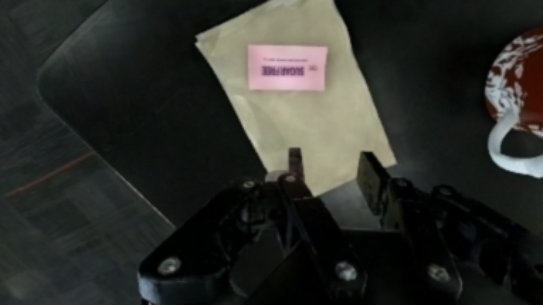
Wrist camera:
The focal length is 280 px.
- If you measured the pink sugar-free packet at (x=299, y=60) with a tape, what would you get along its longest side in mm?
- About 61 mm.
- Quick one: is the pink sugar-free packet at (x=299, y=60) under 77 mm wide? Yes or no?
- yes
